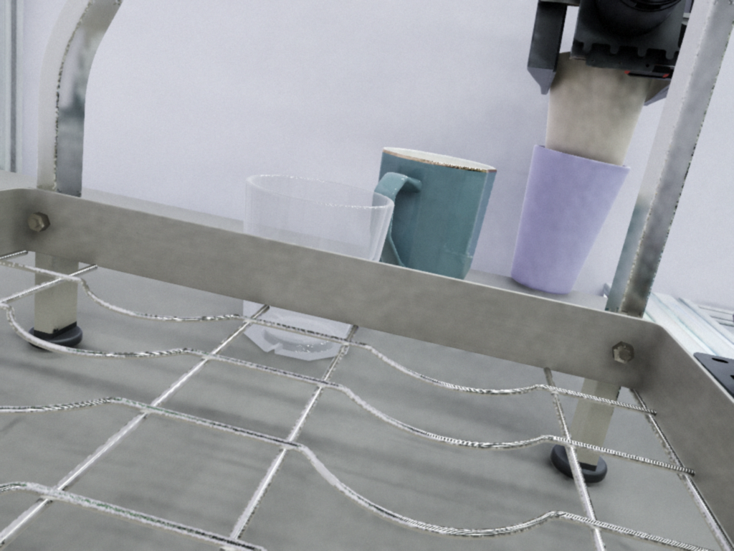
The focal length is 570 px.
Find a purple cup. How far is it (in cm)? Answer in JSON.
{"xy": [568, 222], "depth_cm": 51.4}
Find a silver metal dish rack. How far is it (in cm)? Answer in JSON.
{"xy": [678, 411], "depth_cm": 19.4}
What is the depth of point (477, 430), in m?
0.278
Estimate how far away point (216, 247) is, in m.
0.249
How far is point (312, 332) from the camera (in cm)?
22.6
